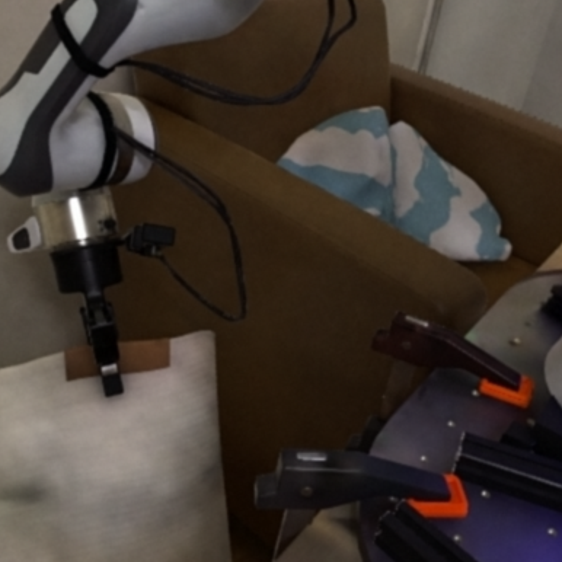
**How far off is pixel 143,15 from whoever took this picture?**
~58 cm.

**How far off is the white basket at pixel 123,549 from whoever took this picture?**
~84 cm.

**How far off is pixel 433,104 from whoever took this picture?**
~148 cm.

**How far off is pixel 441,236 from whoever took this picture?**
~131 cm.

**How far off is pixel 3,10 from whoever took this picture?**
~105 cm.

